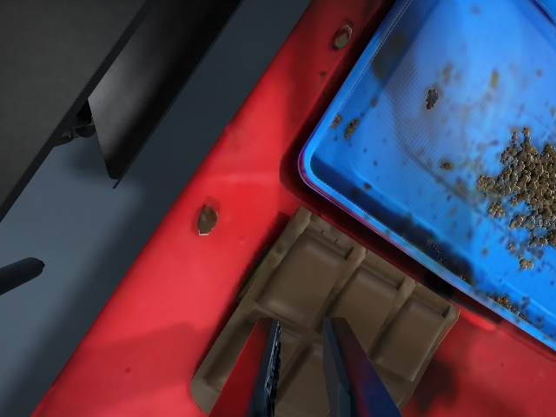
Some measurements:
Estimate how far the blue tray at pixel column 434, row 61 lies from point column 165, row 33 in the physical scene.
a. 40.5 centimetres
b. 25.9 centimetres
b. 25.9 centimetres
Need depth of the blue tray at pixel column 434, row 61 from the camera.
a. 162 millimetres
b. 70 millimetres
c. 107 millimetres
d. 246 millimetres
a. 162 millimetres
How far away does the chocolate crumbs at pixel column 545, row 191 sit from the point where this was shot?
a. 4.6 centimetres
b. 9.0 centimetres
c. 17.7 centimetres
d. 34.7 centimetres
c. 17.7 centimetres
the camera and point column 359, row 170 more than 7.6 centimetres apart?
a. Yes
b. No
a. Yes
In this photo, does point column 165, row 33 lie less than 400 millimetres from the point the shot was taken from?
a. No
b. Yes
b. Yes
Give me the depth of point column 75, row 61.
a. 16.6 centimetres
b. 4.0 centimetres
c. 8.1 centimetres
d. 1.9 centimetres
a. 16.6 centimetres
